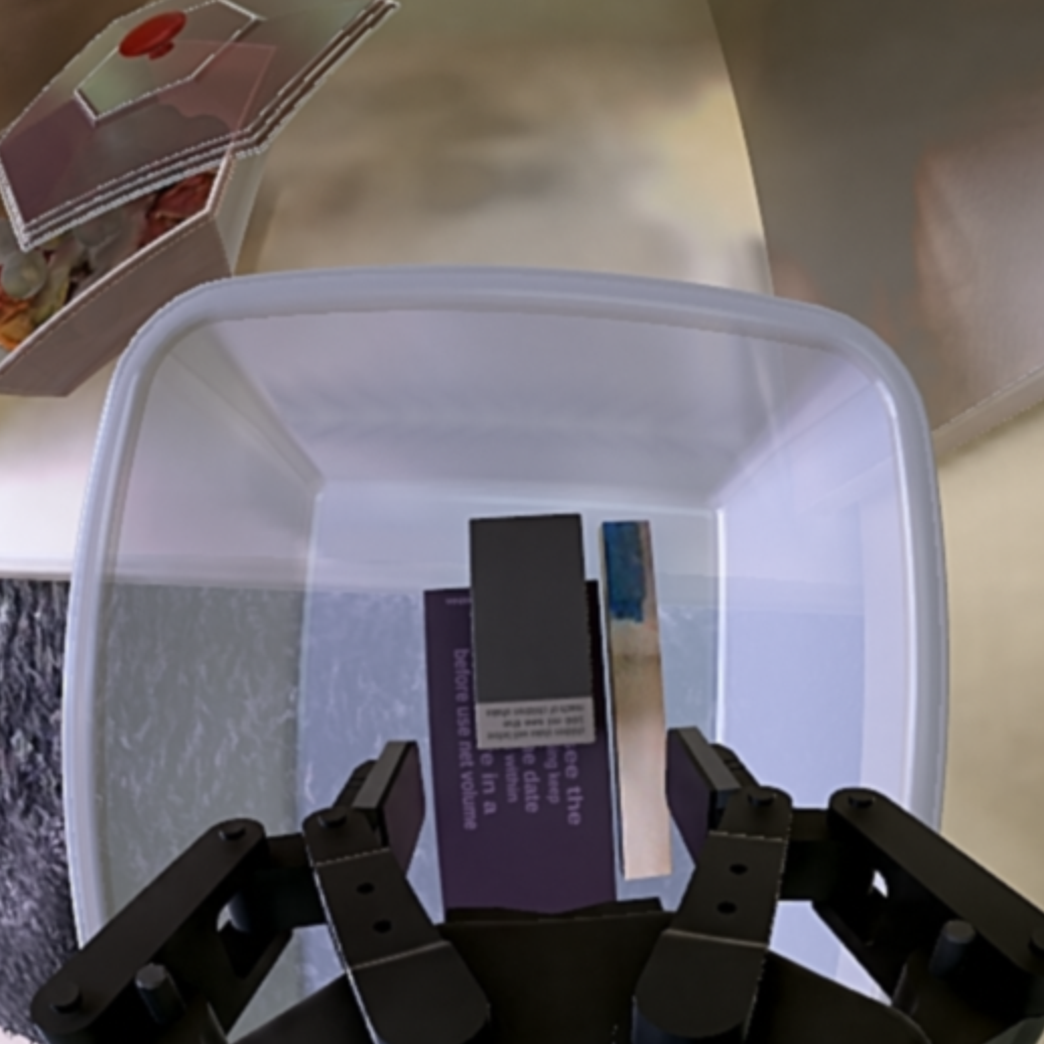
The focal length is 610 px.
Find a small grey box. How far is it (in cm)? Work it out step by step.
Location: (549, 684)
Edges: (523, 516), (536, 745)
Size in the image = √((536 − 523)² + (745 − 516)²) = 229 px
Real size ≈ 7.2 cm
Depth = focal length × real size ÷ size in the image = 610 × 7.2 ÷ 229 = 19.2 cm
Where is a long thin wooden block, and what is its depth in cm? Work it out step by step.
Location: (645, 817)
Edges: (624, 520), (647, 876)
Size in the image = √((647 − 624)² + (876 − 520)²) = 357 px
Real size ≈ 13.2 cm
Depth = focal length × real size ÷ size in the image = 610 × 13.2 ÷ 357 = 22.6 cm
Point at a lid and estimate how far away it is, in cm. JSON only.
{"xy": [178, 109], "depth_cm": 17.4}
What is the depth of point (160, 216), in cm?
21.3
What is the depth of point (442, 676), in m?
0.21
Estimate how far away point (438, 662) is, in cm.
21.2
